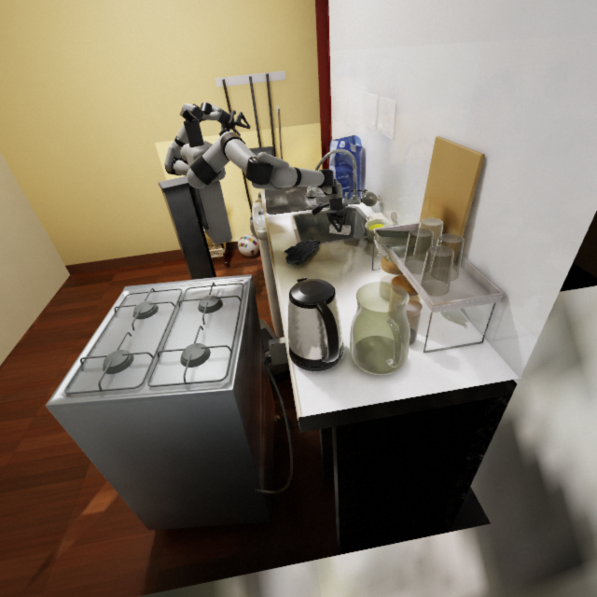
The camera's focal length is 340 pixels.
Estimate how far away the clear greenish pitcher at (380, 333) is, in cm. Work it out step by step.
True size ≈ 22.7 cm
Edge pixels: (380, 281), (380, 374)
Apparent size = 374 - 281 = 93 px
Depth = focal length × true size / apparent size = 340 × 22.7 / 93 = 83.0 cm
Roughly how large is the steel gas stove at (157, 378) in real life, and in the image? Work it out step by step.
True size ≈ 98.5 cm
Edge pixels: (149, 284), (171, 528)
Apparent size = √((171 - 149)² + (528 - 284)²) = 245 px
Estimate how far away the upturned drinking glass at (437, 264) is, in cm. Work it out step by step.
True size ≈ 12.5 cm
Edge pixels: (433, 295), (440, 246)
Apparent size = √((440 - 433)² + (295 - 246)²) = 49 px
Depth = focal length × true size / apparent size = 340 × 12.5 / 49 = 86.7 cm
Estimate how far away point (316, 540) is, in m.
1.38
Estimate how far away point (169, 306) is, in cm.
124.5
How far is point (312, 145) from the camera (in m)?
3.02
